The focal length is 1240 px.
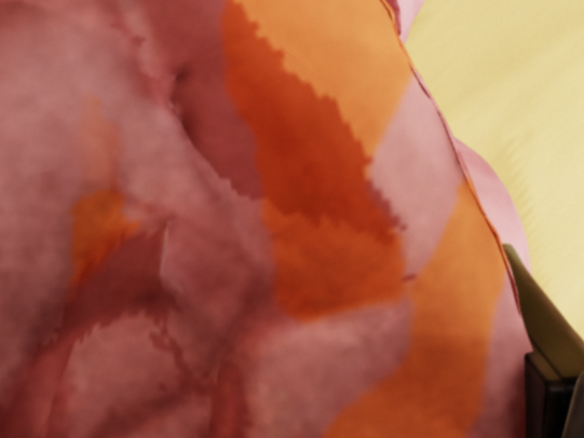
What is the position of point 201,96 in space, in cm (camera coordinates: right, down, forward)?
(-1.0, -1.3, 13.4)

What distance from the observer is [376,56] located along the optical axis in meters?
0.123

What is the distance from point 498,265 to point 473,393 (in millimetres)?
12

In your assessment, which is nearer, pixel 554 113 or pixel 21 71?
pixel 21 71

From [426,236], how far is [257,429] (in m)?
0.025

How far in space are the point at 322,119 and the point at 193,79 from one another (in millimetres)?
17

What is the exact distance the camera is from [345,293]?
12.3cm

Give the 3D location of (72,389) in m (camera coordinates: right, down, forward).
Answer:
(-0.022, 0.018, 0.126)

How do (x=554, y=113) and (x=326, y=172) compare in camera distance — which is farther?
(x=554, y=113)

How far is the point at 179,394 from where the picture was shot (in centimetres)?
12.3

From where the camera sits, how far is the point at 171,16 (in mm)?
131

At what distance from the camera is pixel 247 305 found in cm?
12.6

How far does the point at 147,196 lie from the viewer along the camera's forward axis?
0.134 m

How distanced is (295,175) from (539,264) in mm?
213

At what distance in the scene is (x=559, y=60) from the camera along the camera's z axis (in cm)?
31.5

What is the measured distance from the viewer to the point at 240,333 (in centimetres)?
12.2

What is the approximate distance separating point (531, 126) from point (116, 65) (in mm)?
194

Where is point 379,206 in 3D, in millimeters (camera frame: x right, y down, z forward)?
(9, -1, 123)

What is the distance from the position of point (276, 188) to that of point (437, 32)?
0.507ft

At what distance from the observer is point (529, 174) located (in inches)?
12.54
